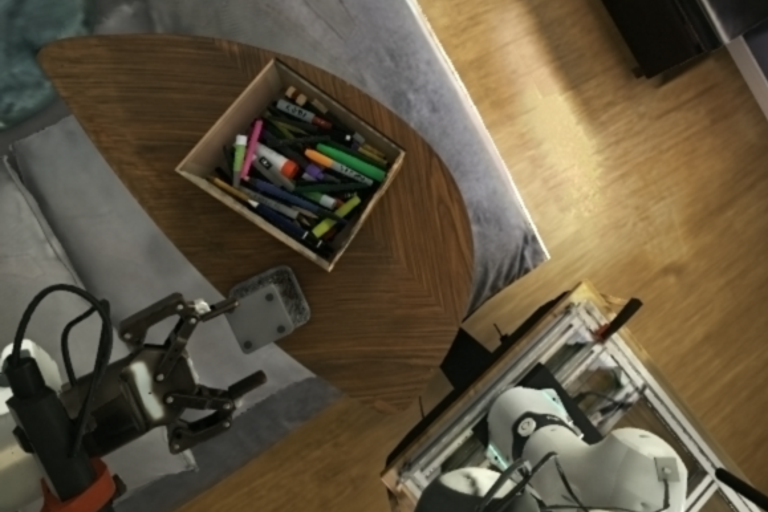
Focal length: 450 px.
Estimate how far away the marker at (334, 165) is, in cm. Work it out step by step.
Actual span ≈ 10.6 cm
Endpoints: (306, 151), (371, 184)
Span in the image = √((371 - 306)² + (184 - 151)²) = 73 px
Depth = focal length × actual span / span in the image = 450 × 10.6 / 73 = 65.3 cm
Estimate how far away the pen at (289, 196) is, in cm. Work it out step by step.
Actual span ≈ 15.5 cm
Endpoints: (244, 177), (347, 222)
Span in the image = √((347 - 244)² + (222 - 177)²) = 112 px
Depth = focal length × actual span / span in the image = 450 × 15.5 / 112 = 62.3 cm
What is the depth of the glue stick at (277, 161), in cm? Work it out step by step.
Actual span ≈ 6.7 cm
Endpoints: (255, 147), (295, 173)
Span in the image = √((295 - 255)² + (173 - 147)²) = 48 px
Depth = focal length × actual span / span in the image = 450 × 6.7 / 48 = 62.8 cm
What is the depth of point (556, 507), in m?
0.440
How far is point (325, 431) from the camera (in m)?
1.664
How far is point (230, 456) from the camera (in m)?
1.137
